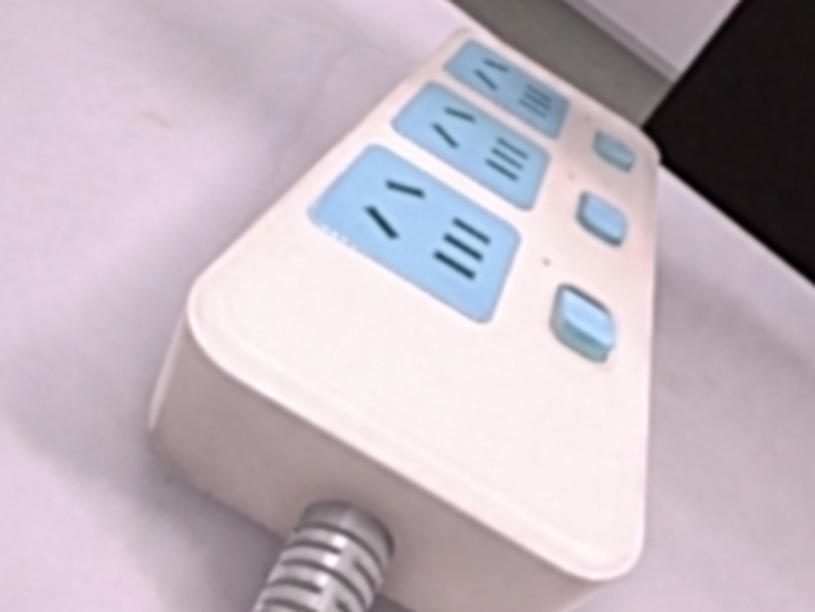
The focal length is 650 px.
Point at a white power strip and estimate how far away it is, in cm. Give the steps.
Pixel: (419, 324)
Edge pixels: (273, 205), (624, 573)
Span in pixels = √((624 - 273)² + (573 - 205)²) = 509 px
Actual span ≈ 7.2 cm
Depth = focal length × actual span / span in pixels = 650 × 7.2 / 509 = 9.2 cm
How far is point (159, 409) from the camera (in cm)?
9.3
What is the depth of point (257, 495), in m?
0.091
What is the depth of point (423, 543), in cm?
8.6
